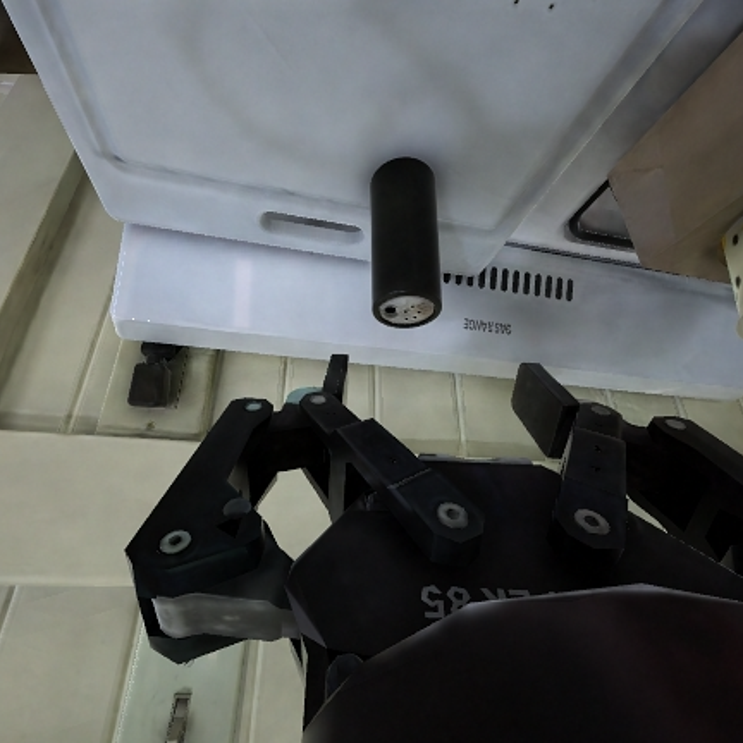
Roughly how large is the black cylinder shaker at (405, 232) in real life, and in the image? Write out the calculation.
Actual size ≈ 9.9 cm
Edge pixels: (404, 156), (407, 328)
Apparent size = √((407 - 404)² + (328 - 156)²) = 172 px
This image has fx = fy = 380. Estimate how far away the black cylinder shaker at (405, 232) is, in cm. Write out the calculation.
Depth = focal length × actual size / apparent size = 380 × 9.9 / 172 = 21.9 cm
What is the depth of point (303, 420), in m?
0.116
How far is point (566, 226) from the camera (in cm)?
33.5
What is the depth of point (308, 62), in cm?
18.2
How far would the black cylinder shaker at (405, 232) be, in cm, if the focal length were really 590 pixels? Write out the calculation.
Depth = focal length × actual size / apparent size = 590 × 9.9 / 172 = 34.0 cm
